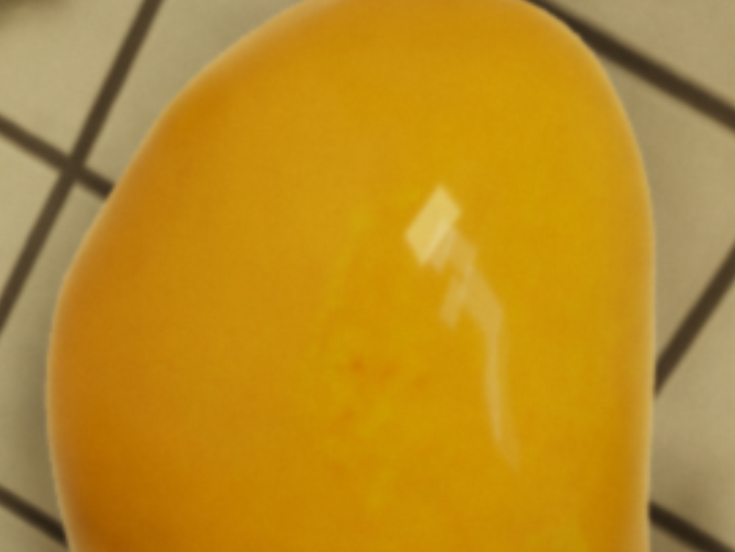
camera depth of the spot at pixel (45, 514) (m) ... 0.20
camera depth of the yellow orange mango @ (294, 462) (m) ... 0.13
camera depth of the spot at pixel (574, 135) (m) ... 0.13
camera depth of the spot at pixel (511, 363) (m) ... 0.13
